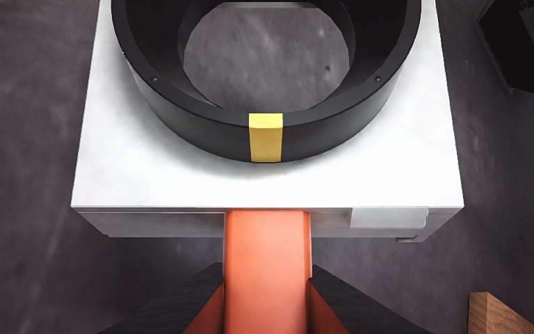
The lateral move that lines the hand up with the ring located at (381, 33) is 2.4 centimetres to the right.
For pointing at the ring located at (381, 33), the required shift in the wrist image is up.
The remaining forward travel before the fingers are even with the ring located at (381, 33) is 1.4 centimetres.
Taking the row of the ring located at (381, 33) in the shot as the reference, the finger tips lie below it.
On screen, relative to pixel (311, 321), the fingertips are higher.
